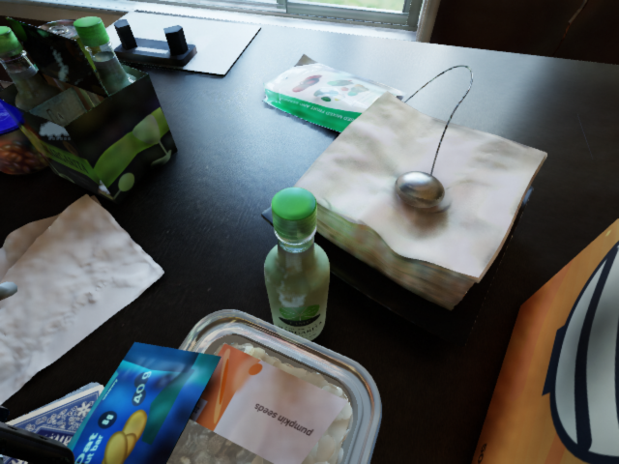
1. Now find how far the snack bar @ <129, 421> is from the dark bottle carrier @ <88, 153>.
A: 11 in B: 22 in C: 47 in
A
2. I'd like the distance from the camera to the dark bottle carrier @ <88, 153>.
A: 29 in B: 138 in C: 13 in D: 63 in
C
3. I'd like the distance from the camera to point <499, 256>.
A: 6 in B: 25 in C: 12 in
C
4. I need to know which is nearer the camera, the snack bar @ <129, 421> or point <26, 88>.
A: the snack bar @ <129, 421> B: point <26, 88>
A
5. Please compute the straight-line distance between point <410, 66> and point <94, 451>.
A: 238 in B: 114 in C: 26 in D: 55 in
C
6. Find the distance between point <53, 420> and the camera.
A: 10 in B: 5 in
A
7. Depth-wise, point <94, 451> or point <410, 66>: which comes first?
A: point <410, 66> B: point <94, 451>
B
